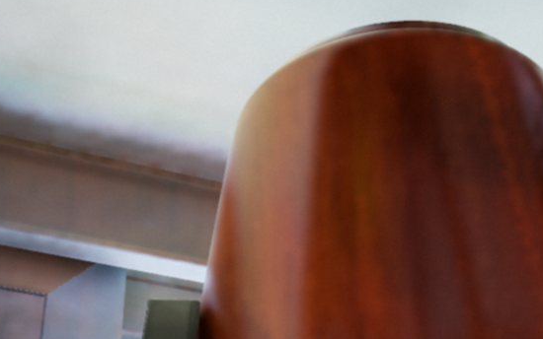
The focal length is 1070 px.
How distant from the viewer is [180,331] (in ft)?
0.475

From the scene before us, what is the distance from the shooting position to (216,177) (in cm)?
25.7

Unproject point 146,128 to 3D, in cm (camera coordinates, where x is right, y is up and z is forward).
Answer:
(-2.8, 0.9, 23.9)

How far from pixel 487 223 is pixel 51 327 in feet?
0.440

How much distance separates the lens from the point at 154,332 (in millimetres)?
145

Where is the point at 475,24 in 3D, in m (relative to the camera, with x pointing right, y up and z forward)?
(0.039, 0.028, 0.209)

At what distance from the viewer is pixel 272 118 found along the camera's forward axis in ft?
0.538

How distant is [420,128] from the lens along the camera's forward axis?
0.492 feet

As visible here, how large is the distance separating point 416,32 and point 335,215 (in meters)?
0.036

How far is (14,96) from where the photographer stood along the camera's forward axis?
0.228 metres

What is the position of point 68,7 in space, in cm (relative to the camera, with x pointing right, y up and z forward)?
(-3.9, 3.1, 20.3)

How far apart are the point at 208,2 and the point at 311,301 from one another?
0.084 m

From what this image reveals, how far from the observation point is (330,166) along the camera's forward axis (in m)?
0.149

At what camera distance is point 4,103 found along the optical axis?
231mm

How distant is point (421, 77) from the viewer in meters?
0.157

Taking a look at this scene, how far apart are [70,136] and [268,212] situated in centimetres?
10.2

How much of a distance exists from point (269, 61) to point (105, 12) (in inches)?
1.39
